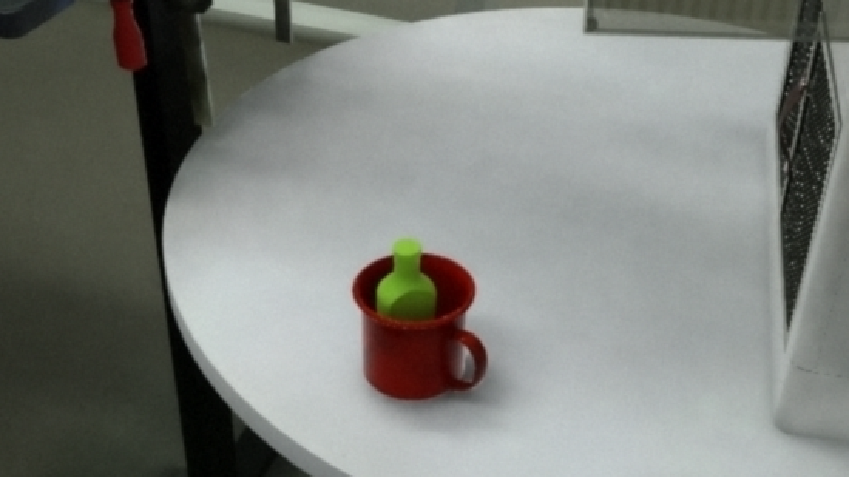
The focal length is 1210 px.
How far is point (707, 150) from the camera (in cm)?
128.9
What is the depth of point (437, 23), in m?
1.483
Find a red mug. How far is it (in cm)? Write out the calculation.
Position in the image: (428, 354)
Opposite edges: (361, 334), (466, 319)
Span in the image = sqrt((466 - 361)^2 + (334 - 319)^2) = 106 px
Actual span: about 8.0 cm
Distance = focal length * actual span / span in the image = 1210 * 8.0 / 106 = 91.3 cm
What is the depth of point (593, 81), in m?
1.397
